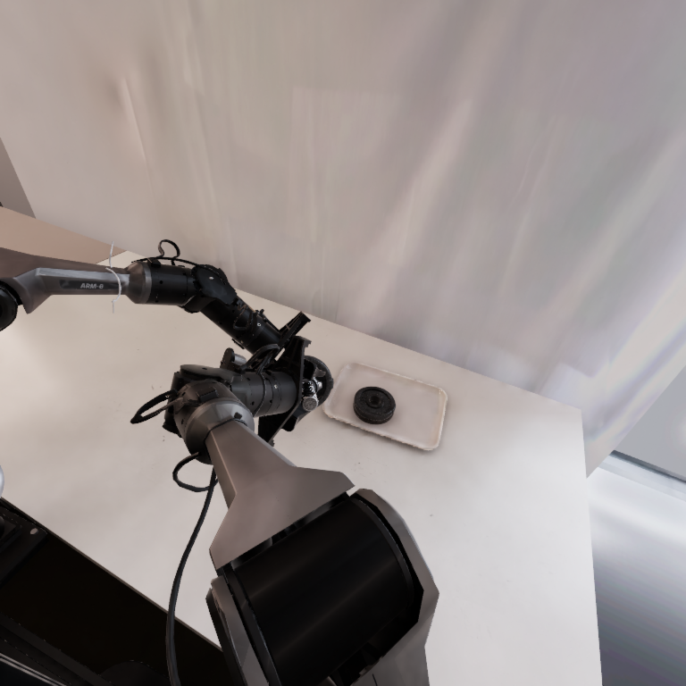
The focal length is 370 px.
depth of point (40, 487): 25.0 in.
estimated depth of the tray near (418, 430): 31.5 in.
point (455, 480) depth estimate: 28.3 in.
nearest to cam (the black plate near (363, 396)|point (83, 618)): The black plate near (363, 396).
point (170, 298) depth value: 20.0 in.
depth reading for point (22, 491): 24.7 in.
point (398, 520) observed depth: 7.3 in.
